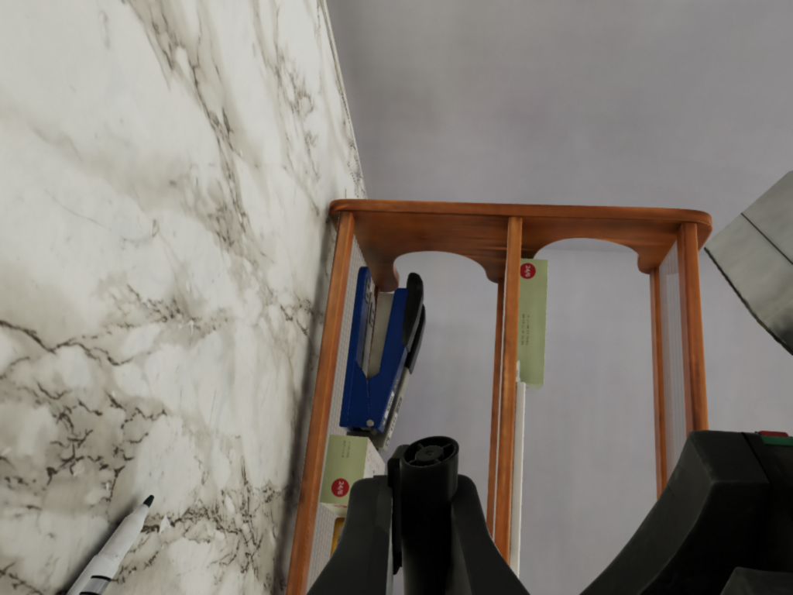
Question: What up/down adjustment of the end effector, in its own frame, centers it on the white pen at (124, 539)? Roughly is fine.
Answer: down: 3in

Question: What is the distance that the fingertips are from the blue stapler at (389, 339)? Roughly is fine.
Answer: 18in

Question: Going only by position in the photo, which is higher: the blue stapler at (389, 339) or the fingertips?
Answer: the blue stapler at (389, 339)

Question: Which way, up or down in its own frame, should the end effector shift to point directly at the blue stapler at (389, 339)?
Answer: down

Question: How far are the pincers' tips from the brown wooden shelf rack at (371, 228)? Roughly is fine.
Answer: 18in

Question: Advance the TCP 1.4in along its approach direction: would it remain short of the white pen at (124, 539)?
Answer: yes

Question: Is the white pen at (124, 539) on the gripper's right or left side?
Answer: left

